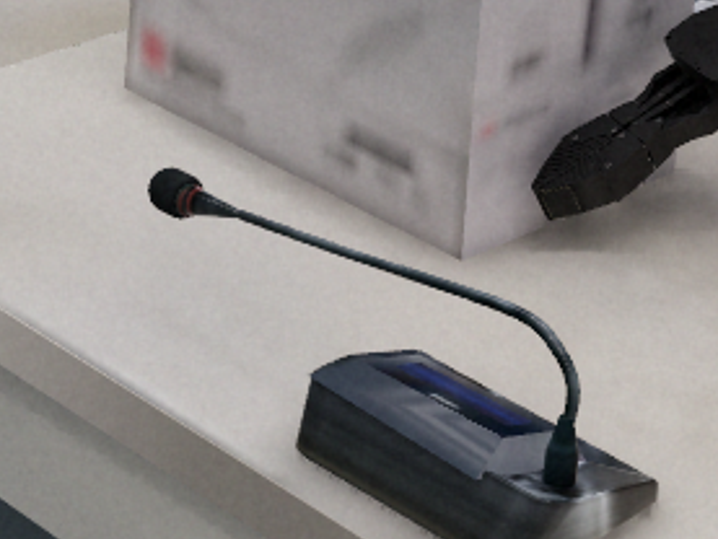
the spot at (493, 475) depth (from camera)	2.05 m
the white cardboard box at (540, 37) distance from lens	2.35 m
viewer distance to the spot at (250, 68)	2.48 m
